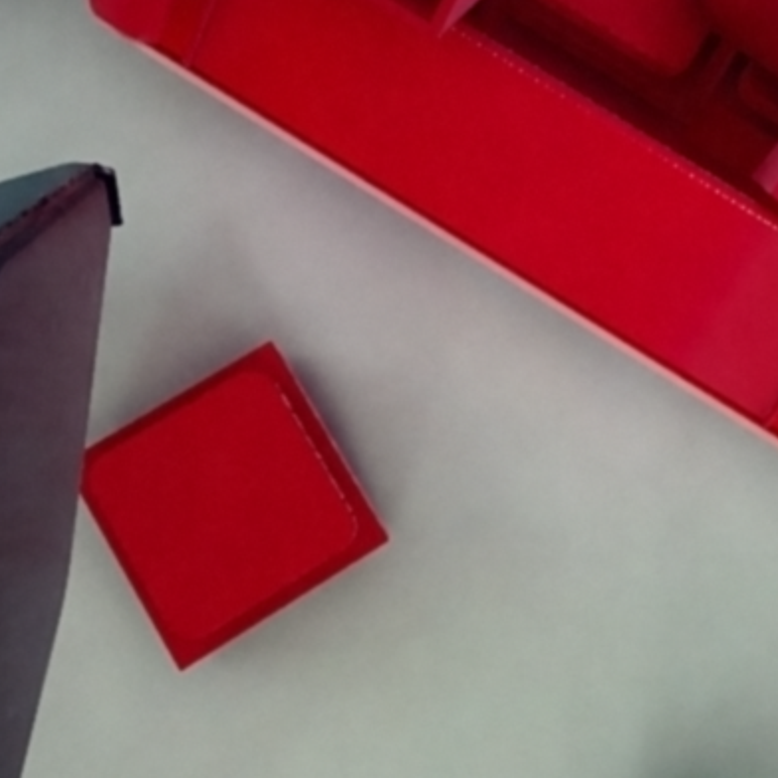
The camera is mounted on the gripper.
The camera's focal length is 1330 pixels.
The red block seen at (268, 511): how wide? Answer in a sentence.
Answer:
The red block seen at (268, 511) has a width of 0.031 m.
